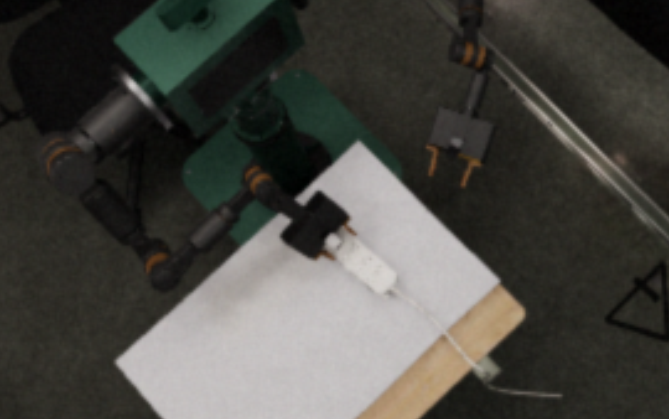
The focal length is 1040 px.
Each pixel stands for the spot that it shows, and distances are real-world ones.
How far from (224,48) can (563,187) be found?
4.736 feet

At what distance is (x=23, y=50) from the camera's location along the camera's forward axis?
3037 mm

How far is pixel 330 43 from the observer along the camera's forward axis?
11.279ft

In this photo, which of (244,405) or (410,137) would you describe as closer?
(244,405)

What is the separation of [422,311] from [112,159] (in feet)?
4.617

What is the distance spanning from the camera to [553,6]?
11.027 feet

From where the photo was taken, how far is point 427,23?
11.181ft

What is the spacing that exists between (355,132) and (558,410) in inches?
39.55

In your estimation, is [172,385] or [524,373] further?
[524,373]

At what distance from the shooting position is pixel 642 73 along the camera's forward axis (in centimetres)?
325.1

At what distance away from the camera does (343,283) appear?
2.511m

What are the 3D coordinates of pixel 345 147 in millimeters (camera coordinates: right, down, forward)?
(34, -180, 3048)

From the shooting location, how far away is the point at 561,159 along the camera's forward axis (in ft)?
10.527

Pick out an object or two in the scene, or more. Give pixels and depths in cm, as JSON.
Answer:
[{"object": "white power strip", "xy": [380, 286], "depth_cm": 246.4}]

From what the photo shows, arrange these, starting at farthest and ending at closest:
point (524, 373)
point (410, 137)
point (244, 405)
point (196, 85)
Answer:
point (410, 137) > point (524, 373) > point (244, 405) > point (196, 85)

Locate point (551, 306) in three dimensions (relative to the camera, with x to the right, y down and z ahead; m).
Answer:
(0.649, 0.289, 3.082)

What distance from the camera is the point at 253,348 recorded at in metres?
2.498

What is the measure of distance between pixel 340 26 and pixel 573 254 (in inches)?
42.09
